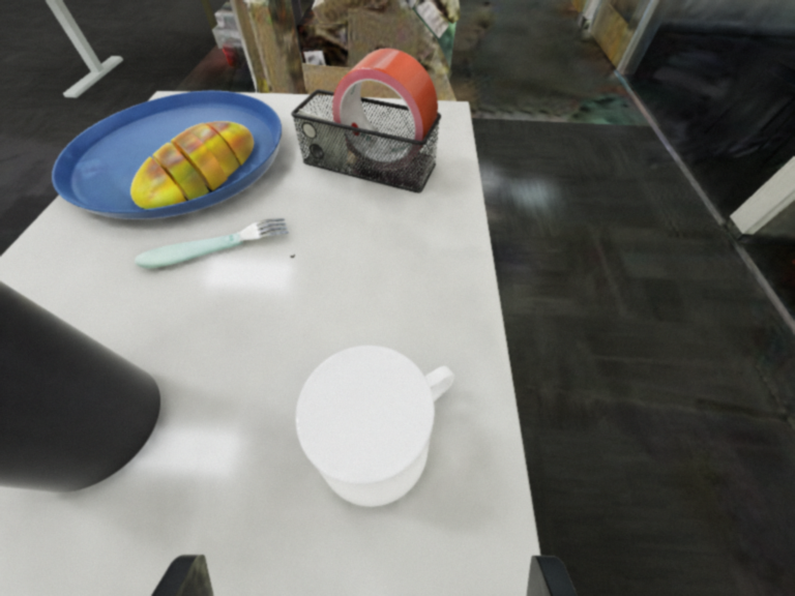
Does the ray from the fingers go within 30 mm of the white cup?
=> Yep.
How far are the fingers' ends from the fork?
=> 295 mm.
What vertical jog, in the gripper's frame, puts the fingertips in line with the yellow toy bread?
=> 123 mm up.
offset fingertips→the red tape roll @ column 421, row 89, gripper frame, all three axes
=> 30 mm right, 191 mm up, 281 mm forward.
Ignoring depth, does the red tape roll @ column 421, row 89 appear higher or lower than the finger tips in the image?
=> Higher.
